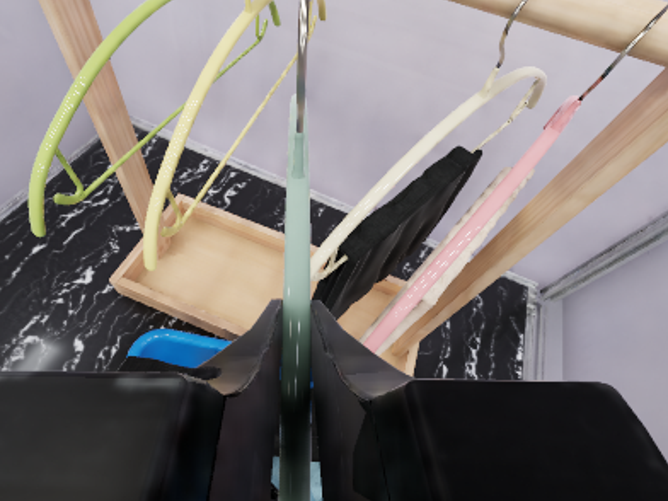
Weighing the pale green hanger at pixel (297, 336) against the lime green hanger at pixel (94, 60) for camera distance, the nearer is the pale green hanger.
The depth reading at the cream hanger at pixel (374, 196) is 0.274 m.
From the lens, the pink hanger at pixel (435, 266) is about 0.254 m away.
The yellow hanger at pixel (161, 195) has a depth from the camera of 0.265 m.
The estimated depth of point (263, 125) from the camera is 0.808 m.
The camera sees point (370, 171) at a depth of 0.814 m.
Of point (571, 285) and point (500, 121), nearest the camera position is point (500, 121).
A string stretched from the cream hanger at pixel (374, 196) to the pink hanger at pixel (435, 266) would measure 0.070 m.
